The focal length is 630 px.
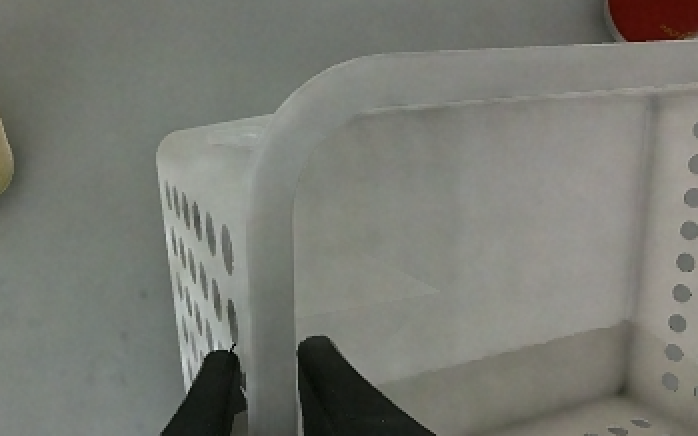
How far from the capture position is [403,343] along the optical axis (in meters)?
0.272

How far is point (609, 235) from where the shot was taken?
318 millimetres

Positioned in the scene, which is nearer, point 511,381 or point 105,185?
point 105,185

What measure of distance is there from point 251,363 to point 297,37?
0.267m

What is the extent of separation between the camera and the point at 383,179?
0.254 meters

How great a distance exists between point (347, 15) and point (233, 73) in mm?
73

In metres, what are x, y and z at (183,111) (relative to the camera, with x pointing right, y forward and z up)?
(-0.078, 0.293, 0.049)

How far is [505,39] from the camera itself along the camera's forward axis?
1.249ft

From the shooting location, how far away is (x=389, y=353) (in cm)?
26.9

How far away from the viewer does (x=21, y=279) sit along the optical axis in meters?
0.246

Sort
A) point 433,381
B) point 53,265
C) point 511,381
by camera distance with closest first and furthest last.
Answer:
point 53,265 < point 433,381 < point 511,381

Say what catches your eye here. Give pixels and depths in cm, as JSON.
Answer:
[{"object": "white basket", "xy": [503, 209], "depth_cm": 28.5}]

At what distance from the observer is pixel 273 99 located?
31.3 cm

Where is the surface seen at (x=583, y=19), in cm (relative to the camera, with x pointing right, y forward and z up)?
(13.5, 40.8, 11.5)

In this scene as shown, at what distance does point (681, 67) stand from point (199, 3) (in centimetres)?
24.9

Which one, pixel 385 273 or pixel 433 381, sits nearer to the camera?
pixel 385 273

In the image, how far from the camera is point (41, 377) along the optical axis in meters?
0.239

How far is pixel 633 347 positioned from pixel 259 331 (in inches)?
11.83
